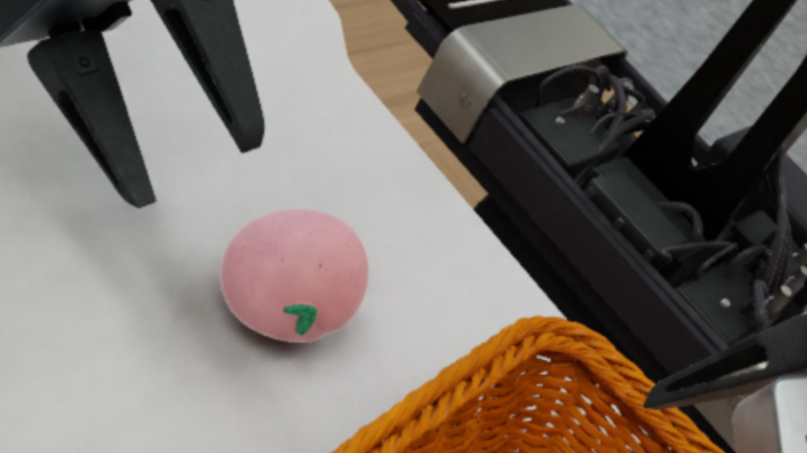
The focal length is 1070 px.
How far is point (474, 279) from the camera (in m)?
0.592
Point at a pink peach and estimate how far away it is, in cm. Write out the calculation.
Pixel: (290, 264)
Edge pixels: (219, 275), (368, 275)
Size in pixels = 368 - 219 = 149 px
Actual size ≈ 6.9 cm
Distance from the camera = focal length · actual size / size in pixels = 1070 · 6.9 / 149 = 49.6 cm
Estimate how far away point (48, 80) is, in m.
0.430
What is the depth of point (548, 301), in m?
0.604
